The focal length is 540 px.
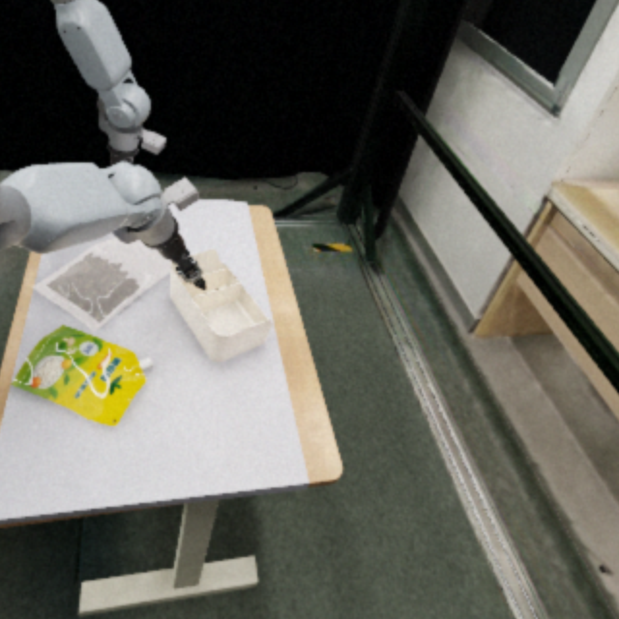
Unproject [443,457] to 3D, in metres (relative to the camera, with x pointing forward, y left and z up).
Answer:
(1.798, -0.417, -0.428)

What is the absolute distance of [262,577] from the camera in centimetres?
147.6

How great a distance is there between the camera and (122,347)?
3.489 feet

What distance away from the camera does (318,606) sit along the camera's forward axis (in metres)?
1.464

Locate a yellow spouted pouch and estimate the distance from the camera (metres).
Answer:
[74,366], 0.999 metres

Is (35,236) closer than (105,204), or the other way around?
(35,236)

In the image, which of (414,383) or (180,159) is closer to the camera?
(414,383)

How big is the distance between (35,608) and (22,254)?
1176mm

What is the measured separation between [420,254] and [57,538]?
5.803ft

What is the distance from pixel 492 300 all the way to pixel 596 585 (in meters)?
0.891

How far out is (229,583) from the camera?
1.424 meters

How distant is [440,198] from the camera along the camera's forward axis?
231.9 cm

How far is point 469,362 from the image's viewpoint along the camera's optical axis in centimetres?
211.6

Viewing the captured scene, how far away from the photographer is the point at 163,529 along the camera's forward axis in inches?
58.82

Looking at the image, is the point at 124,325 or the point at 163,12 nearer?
the point at 124,325

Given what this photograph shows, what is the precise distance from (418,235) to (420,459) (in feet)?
3.642

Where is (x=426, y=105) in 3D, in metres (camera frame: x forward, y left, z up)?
(1.965, -0.453, 0.805)

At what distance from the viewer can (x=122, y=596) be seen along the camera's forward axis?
1.356m
